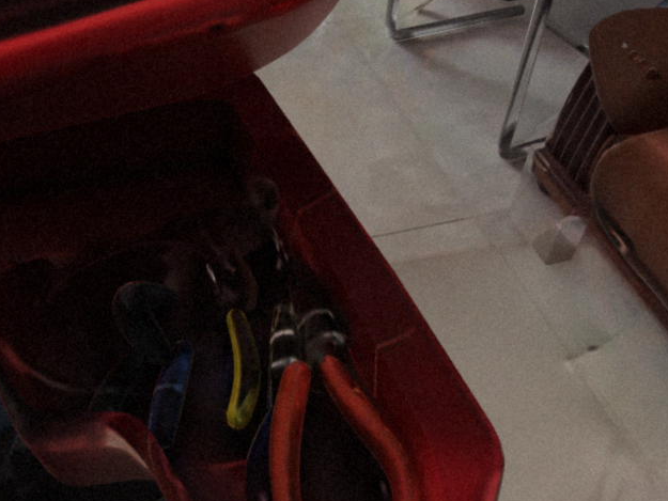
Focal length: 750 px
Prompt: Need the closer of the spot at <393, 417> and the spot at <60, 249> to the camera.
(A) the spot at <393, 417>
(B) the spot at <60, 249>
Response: A

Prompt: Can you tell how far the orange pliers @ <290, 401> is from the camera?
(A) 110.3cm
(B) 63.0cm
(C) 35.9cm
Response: C

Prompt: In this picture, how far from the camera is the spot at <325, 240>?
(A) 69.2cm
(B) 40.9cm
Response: B

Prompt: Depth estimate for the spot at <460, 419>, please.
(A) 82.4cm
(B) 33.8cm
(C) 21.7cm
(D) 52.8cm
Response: B

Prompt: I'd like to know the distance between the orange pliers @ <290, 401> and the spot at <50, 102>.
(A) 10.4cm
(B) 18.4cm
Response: B

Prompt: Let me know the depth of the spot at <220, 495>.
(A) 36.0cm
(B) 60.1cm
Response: A

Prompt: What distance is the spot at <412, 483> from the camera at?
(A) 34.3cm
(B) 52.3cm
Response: A

